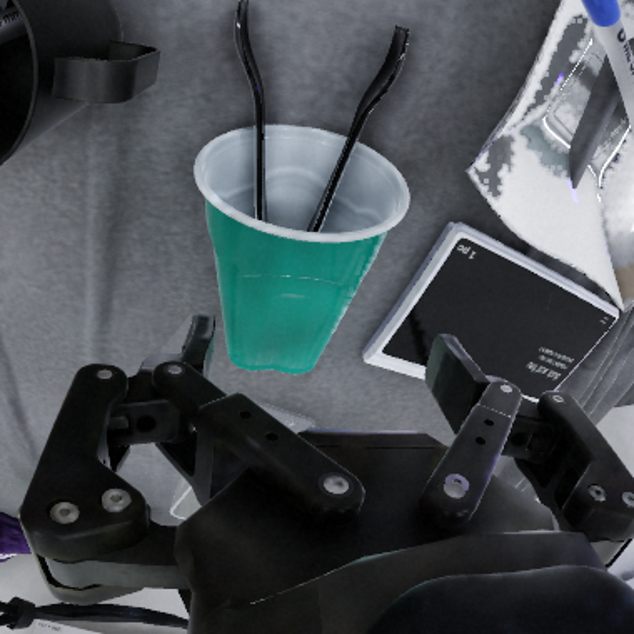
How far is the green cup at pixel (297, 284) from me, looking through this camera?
Approximately 18.8 centimeters.

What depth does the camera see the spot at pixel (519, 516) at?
Approximately 8.5 centimeters.

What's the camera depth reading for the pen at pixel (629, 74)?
Approximately 17.0 centimeters.

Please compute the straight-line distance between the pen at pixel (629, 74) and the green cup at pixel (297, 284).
Approximately 21.0 centimeters.

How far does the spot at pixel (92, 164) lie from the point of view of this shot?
Approximately 21.8 centimeters.

